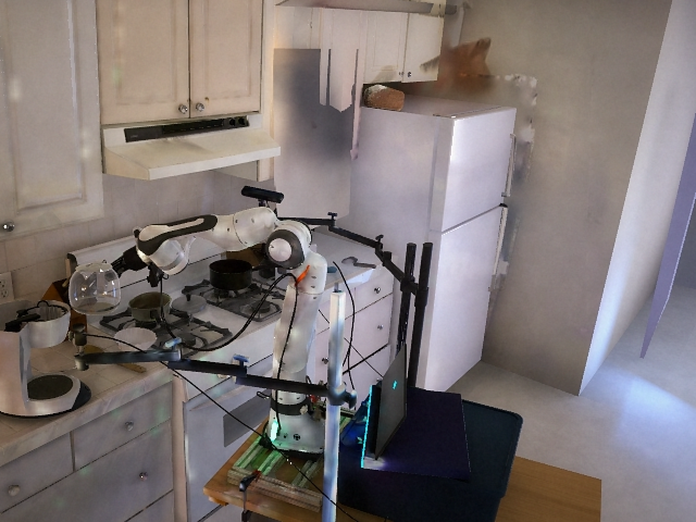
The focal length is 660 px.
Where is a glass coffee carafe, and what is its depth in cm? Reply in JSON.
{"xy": [92, 286], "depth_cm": 197.1}
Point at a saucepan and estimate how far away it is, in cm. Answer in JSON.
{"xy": [140, 311], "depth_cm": 247.9}
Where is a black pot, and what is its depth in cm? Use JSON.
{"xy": [238, 274], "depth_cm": 279.6}
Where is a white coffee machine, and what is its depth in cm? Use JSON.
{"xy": [27, 400], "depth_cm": 189.1}
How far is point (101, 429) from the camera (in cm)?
205.8
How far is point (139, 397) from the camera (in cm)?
215.9
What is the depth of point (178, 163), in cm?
224.3
